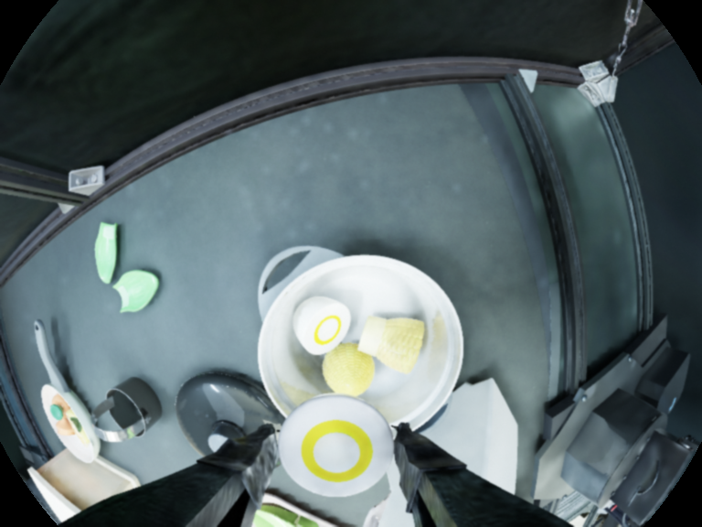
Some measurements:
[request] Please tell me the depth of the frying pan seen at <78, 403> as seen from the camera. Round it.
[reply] In this image, the depth of the frying pan seen at <78, 403> is roughly 17 cm.
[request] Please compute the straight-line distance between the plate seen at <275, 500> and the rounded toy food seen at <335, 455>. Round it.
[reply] The real-world distance between the plate seen at <275, 500> and the rounded toy food seen at <335, 455> is approximately 22 cm.
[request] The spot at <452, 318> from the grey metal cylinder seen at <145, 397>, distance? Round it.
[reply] From the spot at <452, 318> to the grey metal cylinder seen at <145, 397> it is 27 cm.
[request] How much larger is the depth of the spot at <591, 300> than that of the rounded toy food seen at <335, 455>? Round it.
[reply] The camera's distance to the spot at <591, 300> is greater than its distance to the rounded toy food seen at <335, 455> by 14 cm.
